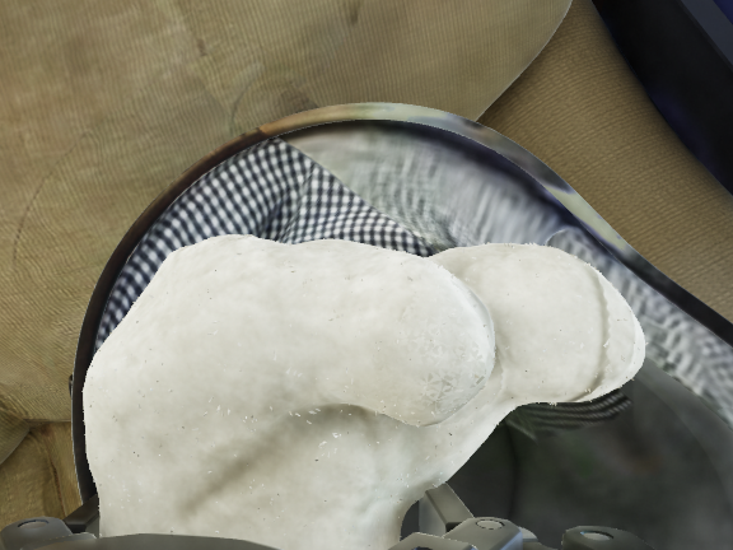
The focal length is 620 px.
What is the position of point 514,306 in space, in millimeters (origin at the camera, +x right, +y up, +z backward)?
(31, -7, -133)

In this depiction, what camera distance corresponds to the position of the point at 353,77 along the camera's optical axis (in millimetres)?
502

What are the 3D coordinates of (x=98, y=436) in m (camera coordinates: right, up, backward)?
(-0.055, -0.033, -0.123)

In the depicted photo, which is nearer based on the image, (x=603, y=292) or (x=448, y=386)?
(x=448, y=386)

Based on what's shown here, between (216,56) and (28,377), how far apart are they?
1.250 ft

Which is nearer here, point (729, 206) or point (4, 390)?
point (729, 206)

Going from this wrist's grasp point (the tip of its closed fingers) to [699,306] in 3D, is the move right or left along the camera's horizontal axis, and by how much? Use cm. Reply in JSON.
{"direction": "right", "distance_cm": 18.8}

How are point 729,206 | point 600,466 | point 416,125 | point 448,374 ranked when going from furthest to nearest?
point 729,206, point 600,466, point 416,125, point 448,374

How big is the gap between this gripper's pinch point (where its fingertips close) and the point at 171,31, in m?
0.388

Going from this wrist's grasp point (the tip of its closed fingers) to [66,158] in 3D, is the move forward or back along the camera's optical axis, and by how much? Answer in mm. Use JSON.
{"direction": "forward", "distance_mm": 269}

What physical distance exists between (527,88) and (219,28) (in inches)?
11.99

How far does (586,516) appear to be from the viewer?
53.9 centimetres

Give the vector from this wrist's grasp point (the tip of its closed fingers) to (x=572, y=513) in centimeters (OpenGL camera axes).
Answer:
(20.6, -14.6, -39.1)

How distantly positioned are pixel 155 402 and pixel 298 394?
1.08 inches

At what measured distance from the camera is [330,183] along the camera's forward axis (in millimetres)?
376

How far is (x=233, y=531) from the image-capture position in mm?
121

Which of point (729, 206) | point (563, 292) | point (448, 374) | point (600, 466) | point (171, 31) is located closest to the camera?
point (448, 374)

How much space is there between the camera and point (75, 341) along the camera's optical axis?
1.862ft

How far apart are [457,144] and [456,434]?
0.812 ft

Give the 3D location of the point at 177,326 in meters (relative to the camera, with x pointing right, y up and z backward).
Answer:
(-0.036, -0.010, -0.116)

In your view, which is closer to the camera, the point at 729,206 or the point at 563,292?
the point at 563,292

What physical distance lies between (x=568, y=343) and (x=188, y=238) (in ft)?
0.851

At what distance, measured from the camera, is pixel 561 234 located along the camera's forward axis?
0.352 meters

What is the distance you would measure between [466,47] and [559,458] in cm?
38.3

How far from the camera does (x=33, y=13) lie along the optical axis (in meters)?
0.419

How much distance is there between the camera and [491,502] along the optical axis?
2.245 ft

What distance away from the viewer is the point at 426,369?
0.363ft
